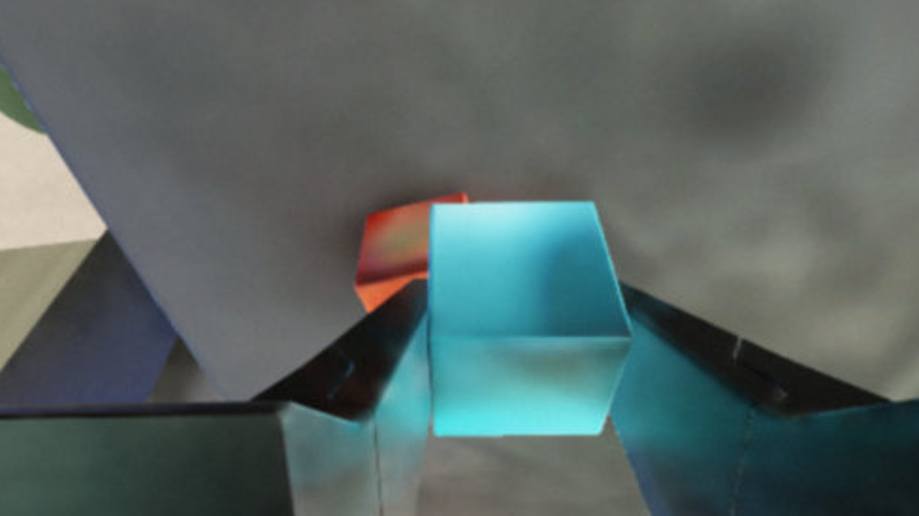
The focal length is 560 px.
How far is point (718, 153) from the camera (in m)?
0.151
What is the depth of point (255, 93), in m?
0.141
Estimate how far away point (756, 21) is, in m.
0.129
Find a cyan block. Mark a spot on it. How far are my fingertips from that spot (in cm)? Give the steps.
Where the fingertips would meet: pixel (498, 303), depth ≈ 11.1 cm
Cyan block: pixel (505, 279), depth ≈ 8.8 cm
Ahead = object depth - fingertip depth = 8.8 - 11.1 = -2.3 cm
Right of the fingertips ≈ -0.1 cm
Down from the fingertips ≈ -0.8 cm
Straight-line distance = sqrt(ahead^2 + right^2 + down^2) = sqrt((-2.3)^2 + (-0.1)^2 + (-0.8)^2) = 2.4 cm
